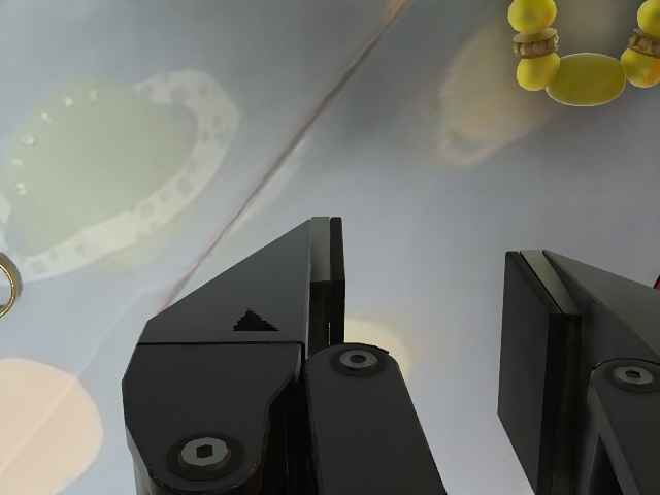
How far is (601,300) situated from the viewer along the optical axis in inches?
3.22

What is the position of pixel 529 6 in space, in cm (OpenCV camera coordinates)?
(3.7, -4.5, 14.6)

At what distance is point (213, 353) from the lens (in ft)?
0.21

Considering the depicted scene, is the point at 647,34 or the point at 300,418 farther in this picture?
the point at 647,34

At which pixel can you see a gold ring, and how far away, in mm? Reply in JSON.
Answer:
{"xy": [11, 300], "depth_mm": 184}

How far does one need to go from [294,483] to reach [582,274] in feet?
0.14

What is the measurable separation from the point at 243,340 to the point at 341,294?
27mm

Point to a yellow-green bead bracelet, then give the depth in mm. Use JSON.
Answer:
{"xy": [589, 72], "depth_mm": 151}

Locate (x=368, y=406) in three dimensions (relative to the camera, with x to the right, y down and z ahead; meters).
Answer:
(0.003, 0.012, 0.058)

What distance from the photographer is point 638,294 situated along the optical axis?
3.32 inches

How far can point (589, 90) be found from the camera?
0.15m

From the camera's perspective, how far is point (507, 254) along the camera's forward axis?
10.7cm

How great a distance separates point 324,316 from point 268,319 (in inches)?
0.88

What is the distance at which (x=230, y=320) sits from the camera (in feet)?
0.23

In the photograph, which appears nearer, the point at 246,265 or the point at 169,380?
the point at 169,380

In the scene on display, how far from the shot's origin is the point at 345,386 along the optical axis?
0.197ft

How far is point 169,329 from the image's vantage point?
0.07 meters

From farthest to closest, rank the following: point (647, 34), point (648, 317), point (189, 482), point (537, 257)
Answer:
point (647, 34) > point (537, 257) > point (648, 317) > point (189, 482)

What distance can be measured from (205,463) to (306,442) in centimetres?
1.5
